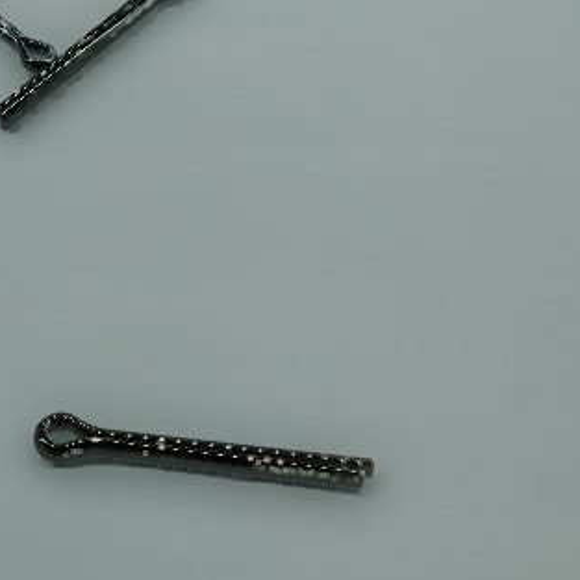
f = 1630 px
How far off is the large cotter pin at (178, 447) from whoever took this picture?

~257 millimetres.

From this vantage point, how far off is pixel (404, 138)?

~304 millimetres.

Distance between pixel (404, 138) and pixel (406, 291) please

~35 millimetres.

